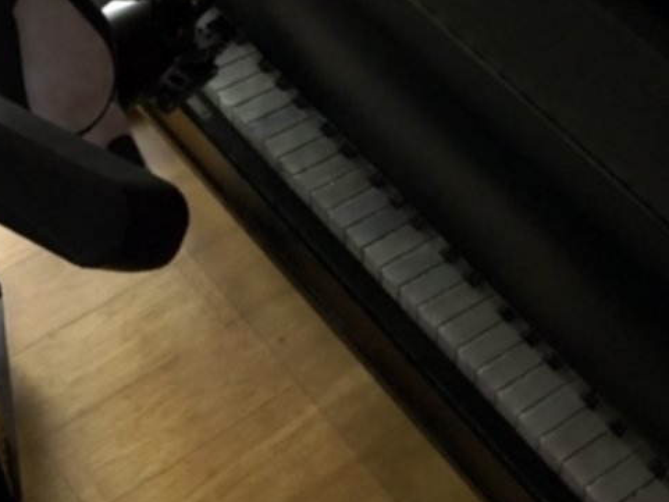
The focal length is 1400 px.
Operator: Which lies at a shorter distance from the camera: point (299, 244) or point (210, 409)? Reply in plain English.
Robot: Point (299, 244) is closest.
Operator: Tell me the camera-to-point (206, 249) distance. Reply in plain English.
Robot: Somewhere near 206cm.
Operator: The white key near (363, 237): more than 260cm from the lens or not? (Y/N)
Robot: N
